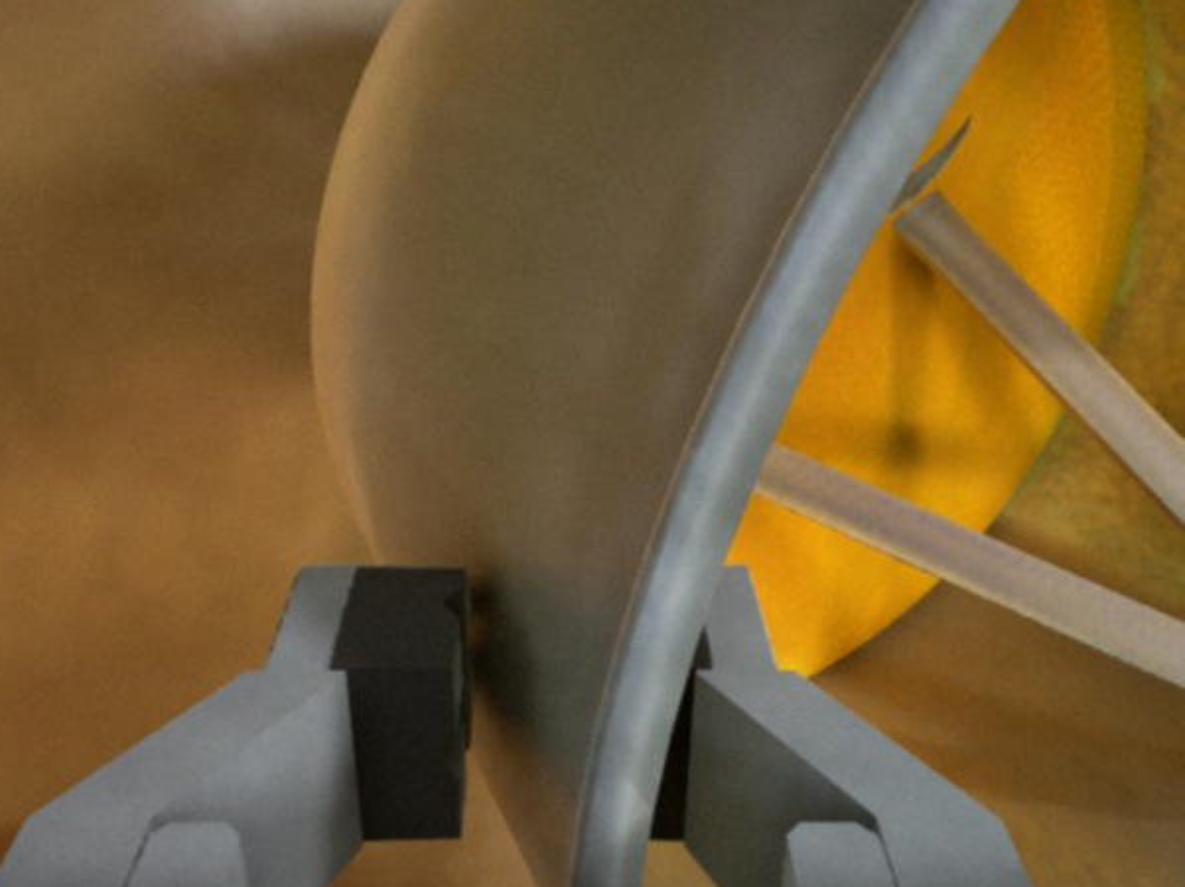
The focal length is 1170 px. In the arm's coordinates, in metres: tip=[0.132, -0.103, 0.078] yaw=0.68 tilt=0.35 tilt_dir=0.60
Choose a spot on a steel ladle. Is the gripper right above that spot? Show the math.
Steel ladle: at (935, 552)
Going straight down, the gripper lands at: (428, 448)
Error right in the image: about 0.078 m
Error up in the image: about -0.032 m
Image right, in the arm's axes = (cos(yaw), sin(yaw)) = (cos(0.68), sin(0.68)) = (0.778, 0.629)
Image up, in the arm's axes = (-sin(yaw), cos(yaw)) = (-0.629, 0.778)
Move = error right * image right + error up * image up = 0.078 * (0.778, 0.629) + (-0.032) * (-0.629, 0.778) = (0.081, 0.024) m
Goal = tip + move = (0.132, -0.103) + (0.081, 0.024) = (0.213, -0.079) m
Distance to move = sqrt(0.081^2 + 0.024^2) = 0.084 m
Lined up (within 0.02 m)? 0.084 >= 0.02, so no
